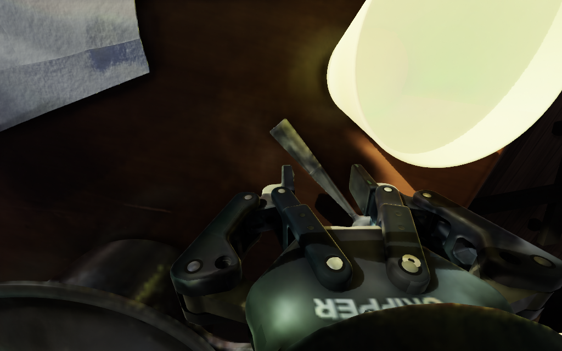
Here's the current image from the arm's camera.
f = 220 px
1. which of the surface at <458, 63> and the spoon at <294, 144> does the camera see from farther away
the spoon at <294, 144>
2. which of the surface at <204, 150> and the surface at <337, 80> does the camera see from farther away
the surface at <204, 150>
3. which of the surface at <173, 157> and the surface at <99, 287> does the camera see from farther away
the surface at <173, 157>
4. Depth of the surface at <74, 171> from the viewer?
17.1 centimetres
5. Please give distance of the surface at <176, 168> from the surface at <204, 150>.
2.7 centimetres
